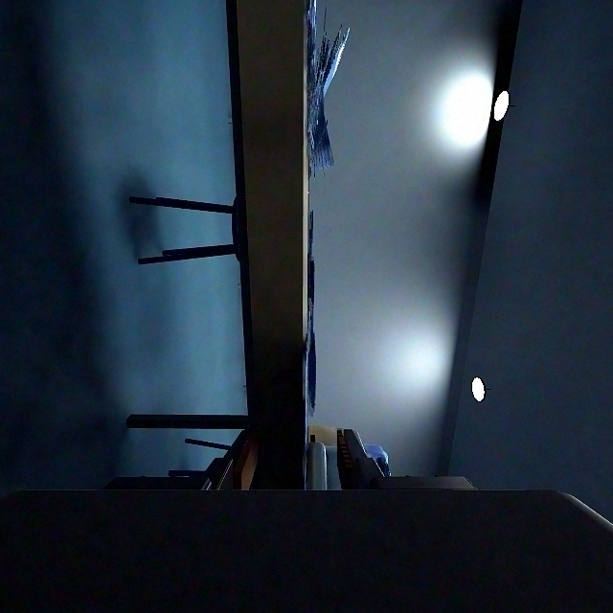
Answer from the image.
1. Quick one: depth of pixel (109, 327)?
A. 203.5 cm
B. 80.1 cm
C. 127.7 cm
C
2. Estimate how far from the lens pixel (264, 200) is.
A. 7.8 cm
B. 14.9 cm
B
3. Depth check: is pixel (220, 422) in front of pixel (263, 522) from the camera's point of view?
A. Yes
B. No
B
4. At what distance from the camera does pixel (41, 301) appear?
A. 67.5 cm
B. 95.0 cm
B
